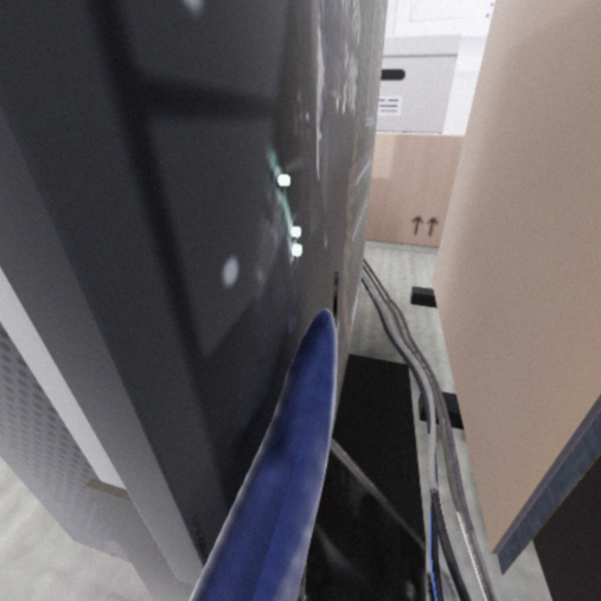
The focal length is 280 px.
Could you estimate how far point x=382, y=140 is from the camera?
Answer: 68.4 centimetres
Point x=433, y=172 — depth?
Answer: 68.8 centimetres
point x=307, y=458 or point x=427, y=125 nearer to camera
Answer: Point x=307, y=458
